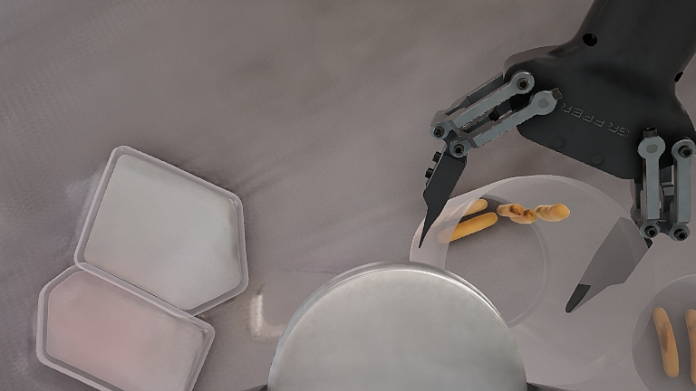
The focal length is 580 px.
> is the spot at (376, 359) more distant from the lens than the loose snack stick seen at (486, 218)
No
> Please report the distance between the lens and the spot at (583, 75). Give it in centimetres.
25.8
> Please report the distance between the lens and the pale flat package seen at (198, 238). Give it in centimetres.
36.6
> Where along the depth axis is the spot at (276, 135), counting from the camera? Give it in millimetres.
383
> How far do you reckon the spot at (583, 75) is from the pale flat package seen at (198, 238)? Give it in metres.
0.242
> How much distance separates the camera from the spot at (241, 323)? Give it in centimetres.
37.8
